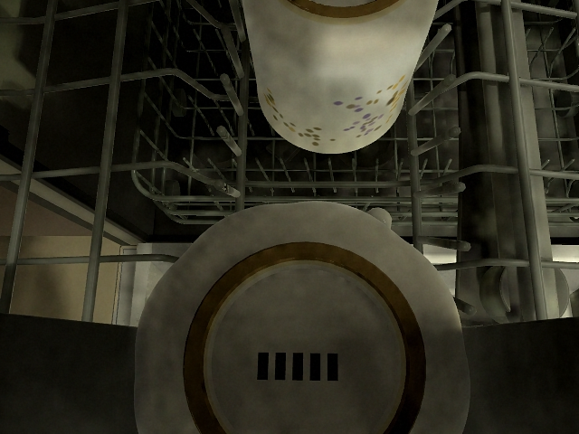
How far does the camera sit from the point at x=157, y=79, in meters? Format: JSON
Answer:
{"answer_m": 0.538}
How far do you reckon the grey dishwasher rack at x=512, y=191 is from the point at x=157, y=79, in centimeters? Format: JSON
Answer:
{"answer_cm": 46.5}
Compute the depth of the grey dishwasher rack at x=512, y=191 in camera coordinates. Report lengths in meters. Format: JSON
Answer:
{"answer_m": 0.176}
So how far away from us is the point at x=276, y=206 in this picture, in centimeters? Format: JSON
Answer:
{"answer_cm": 9.1}
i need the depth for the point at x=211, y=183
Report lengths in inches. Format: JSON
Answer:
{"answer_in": 7.3}
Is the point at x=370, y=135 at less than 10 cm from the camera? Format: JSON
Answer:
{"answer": false}
